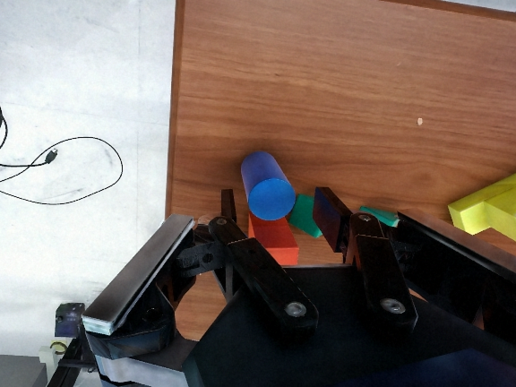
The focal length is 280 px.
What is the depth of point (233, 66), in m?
0.200
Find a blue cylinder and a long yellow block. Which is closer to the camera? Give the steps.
Blue cylinder: at (260, 171), depth: about 18.5 cm
Long yellow block: at (474, 211), depth: about 23.3 cm
Comparison: 18.5 < 23.3
Closer: blue cylinder
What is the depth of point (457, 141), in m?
0.224
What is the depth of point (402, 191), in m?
0.242
